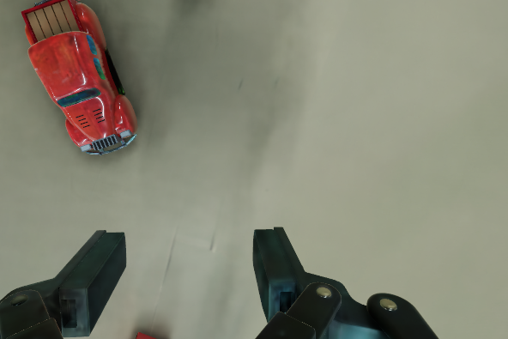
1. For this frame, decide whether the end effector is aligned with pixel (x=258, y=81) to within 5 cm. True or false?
False.
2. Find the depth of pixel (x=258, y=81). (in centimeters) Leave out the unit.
23.8
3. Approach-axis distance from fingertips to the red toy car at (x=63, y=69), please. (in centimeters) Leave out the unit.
4.0
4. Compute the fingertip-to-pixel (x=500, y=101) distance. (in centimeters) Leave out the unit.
28.2
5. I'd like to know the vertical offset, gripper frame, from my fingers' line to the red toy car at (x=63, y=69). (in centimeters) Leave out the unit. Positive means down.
-9.8
